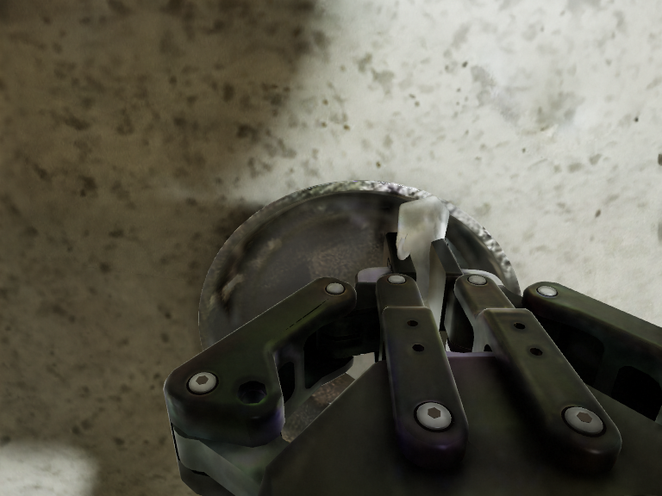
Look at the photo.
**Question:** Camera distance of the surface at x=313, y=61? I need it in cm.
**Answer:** 16.6 cm

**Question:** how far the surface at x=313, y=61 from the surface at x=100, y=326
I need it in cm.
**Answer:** 15.9 cm

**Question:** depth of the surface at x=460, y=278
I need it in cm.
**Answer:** 13.0 cm

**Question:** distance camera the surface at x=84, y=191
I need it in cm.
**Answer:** 18.7 cm

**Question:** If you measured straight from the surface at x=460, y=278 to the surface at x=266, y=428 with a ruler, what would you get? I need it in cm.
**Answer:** 7.3 cm

